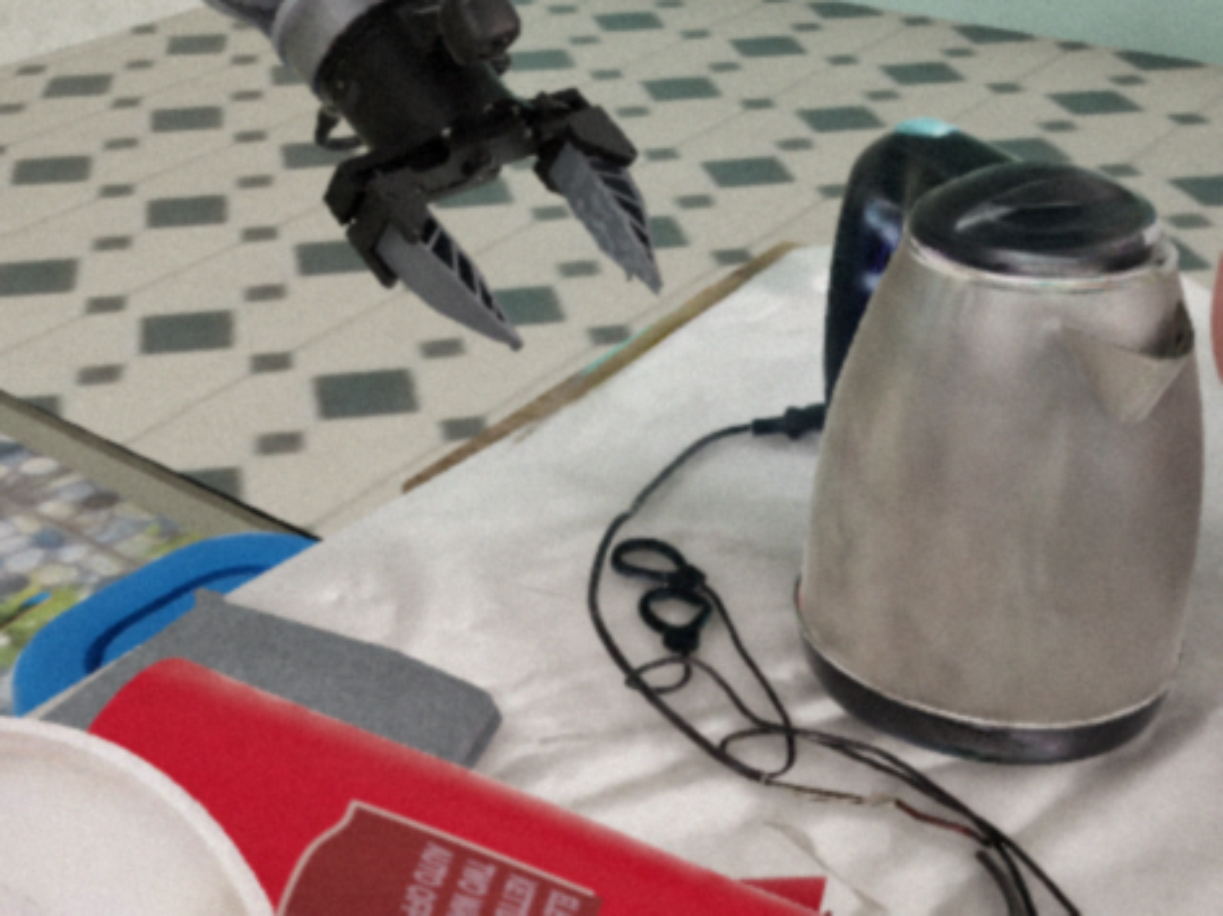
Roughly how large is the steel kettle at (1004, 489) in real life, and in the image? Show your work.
Real span: about 24.7 cm
Edge pixels: (974, 759), (1041, 161)
Span in pixels = sqrt((1041 - 974)^2 + (759 - 161)^2) = 602 px
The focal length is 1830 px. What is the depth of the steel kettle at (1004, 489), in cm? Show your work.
Distance from the camera = focal length * real span / span in pixels = 1830 * 24.7 / 602 = 75.1 cm
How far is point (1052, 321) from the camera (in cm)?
69.7
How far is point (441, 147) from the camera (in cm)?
79.1
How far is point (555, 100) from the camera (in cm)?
83.4
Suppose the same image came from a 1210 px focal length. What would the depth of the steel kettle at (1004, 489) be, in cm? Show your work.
Distance from the camera = focal length * real span / span in pixels = 1210 * 24.7 / 602 = 49.6 cm
